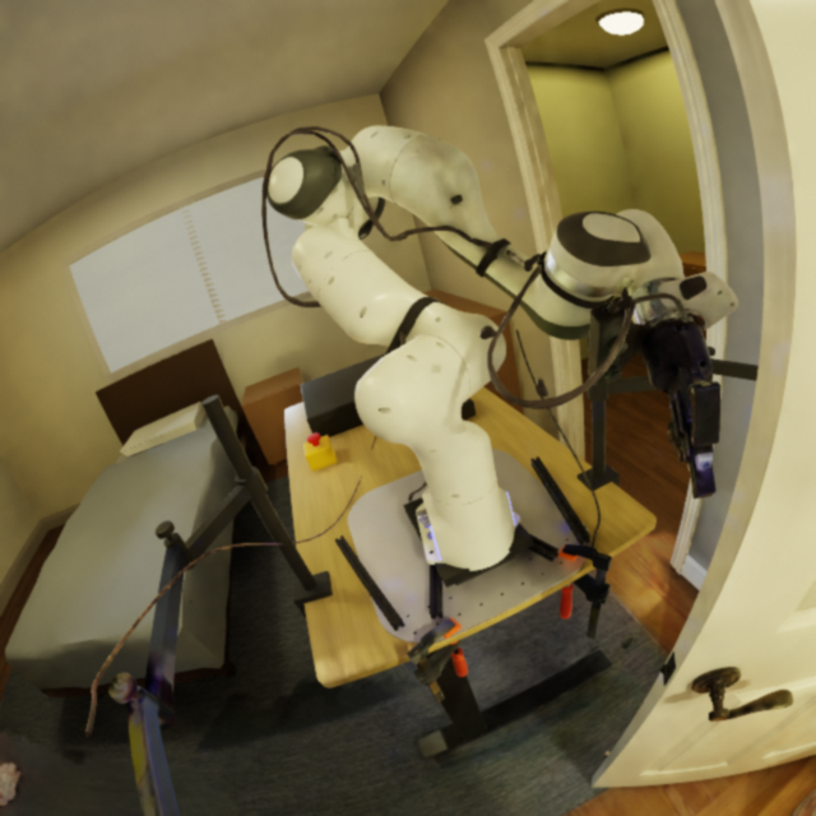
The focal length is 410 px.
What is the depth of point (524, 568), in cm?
66.1
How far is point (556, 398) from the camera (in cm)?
30.4
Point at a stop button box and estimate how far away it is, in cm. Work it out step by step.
Position in the image: (320, 451)
Edge pixels: (311, 433), (325, 466)
Size in the image = √((325 − 311)² + (466 − 433)²) = 36 px
True size ≈ 10.1 cm
Distance from the camera = focal length × true size / size in the image = 410 × 10.1 / 36 = 115.0 cm
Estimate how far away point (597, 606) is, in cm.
64.8
